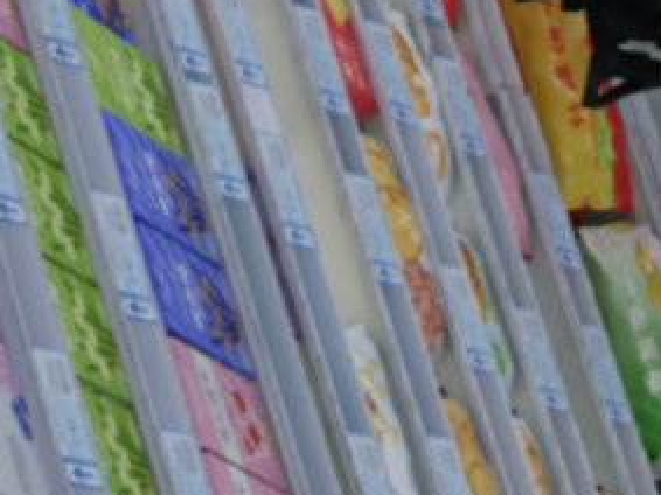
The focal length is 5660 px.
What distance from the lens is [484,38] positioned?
16.172ft

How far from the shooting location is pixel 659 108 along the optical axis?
5297 mm

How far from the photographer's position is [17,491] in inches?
131.95

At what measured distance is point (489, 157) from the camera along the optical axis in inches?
185.99

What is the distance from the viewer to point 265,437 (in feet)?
12.738

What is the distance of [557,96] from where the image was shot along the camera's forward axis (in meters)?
5.070

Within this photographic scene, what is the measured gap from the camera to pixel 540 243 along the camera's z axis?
489.3 centimetres

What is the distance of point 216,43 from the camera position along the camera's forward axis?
4150mm
